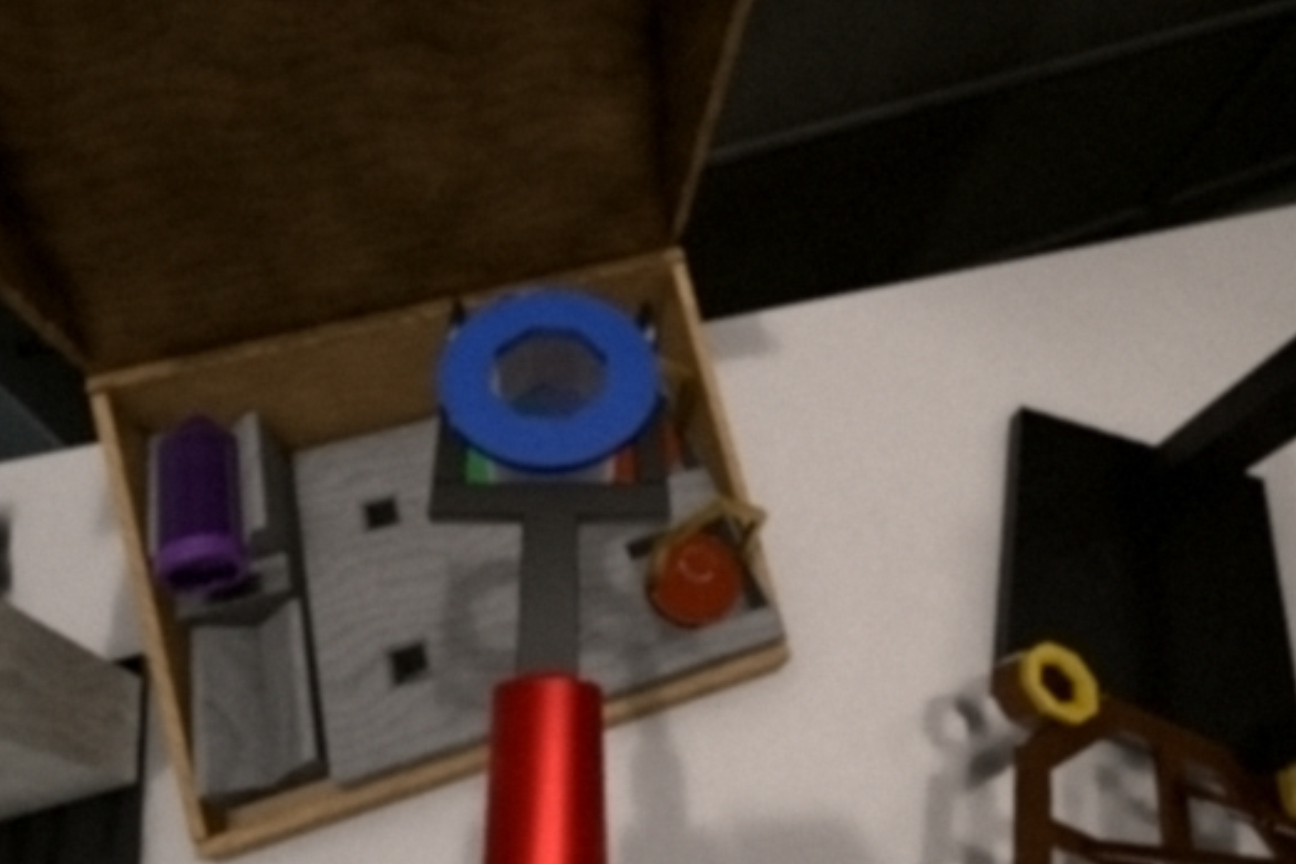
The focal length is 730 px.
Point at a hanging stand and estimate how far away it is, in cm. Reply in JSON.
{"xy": [1145, 527], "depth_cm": 33.5}
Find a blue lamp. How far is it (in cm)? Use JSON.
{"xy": [577, 376], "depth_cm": 16.6}
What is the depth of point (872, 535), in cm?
34.6
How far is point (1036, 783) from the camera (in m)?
0.227
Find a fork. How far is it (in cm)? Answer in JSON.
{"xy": [537, 760], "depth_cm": 10.2}
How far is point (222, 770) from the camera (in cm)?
25.2
